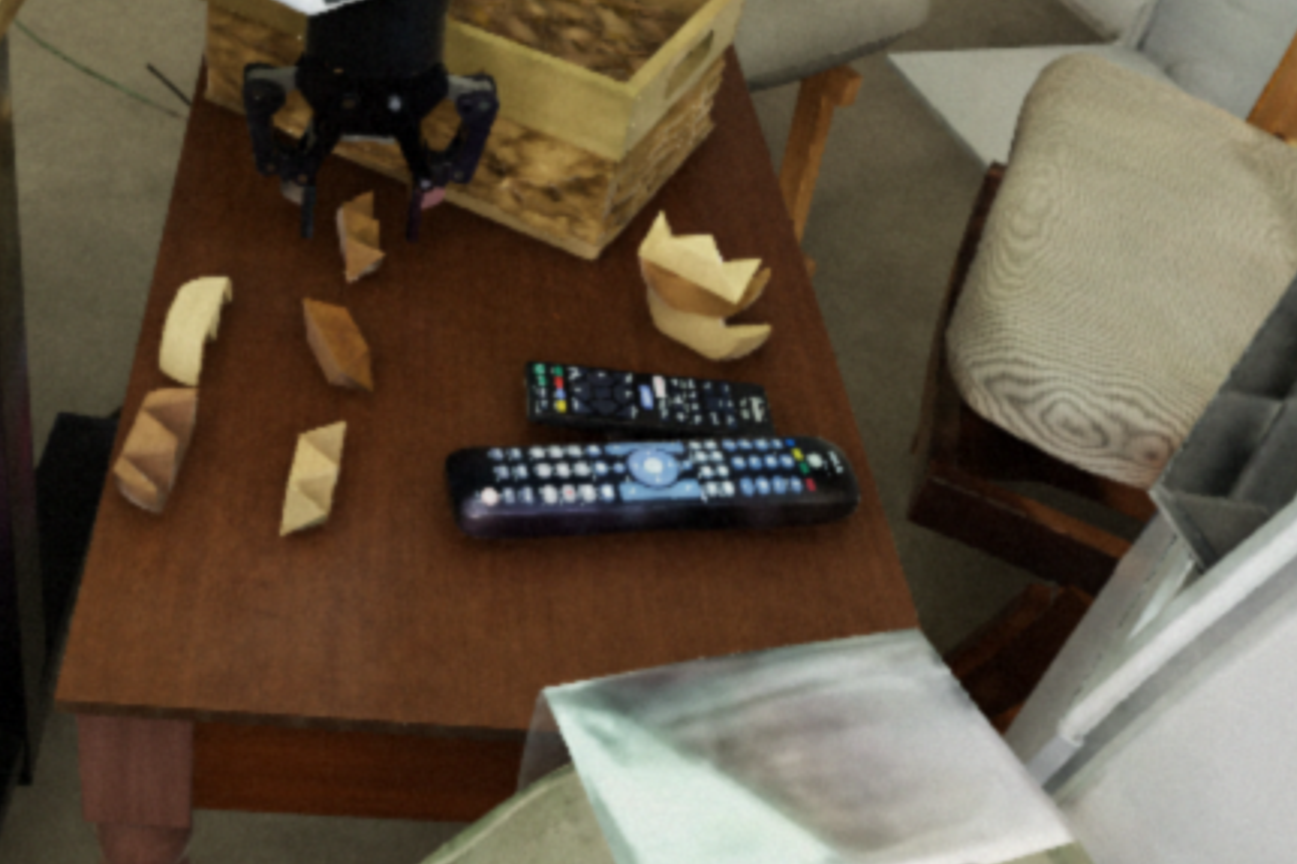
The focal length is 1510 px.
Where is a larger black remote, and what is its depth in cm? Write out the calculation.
Position in the image: (476, 507)
Edges: (445, 494), (856, 480)
Size in the image = sqrt((856 - 445)^2 + (494 - 480)^2) = 411 px
Real size: about 20.6 cm
Distance from the camera = focal length * real size / size in the image = 1510 * 20.6 / 411 = 75.7 cm
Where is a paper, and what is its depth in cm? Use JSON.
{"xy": [820, 724], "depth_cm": 51.1}
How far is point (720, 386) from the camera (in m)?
0.805
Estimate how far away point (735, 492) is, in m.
0.733
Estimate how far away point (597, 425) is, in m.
0.774
